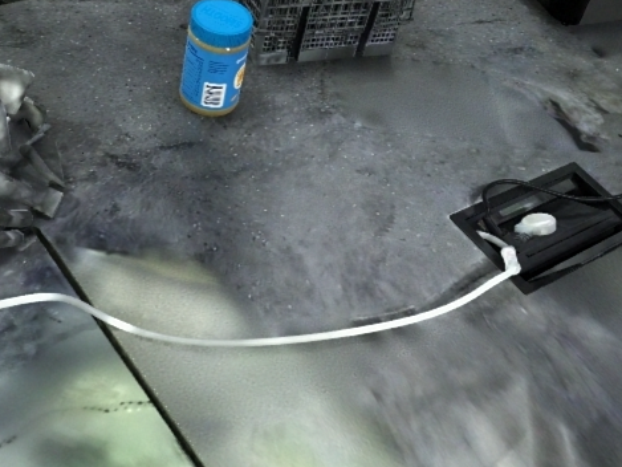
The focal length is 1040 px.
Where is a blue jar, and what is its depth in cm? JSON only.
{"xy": [216, 77], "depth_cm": 122.6}
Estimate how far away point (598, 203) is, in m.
1.32
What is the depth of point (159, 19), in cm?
138.8
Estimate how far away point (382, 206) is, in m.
1.23
